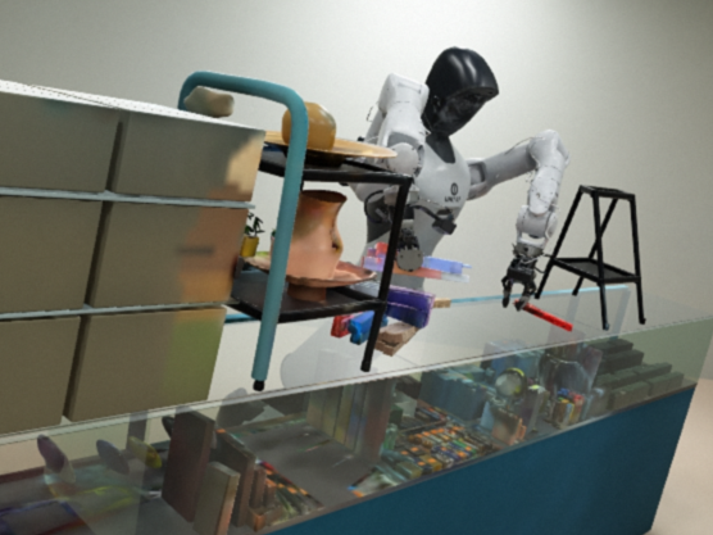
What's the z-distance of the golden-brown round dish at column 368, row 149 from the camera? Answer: 1.50 metres
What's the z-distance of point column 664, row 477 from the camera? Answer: 3.01 metres
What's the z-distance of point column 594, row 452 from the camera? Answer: 2.42 metres
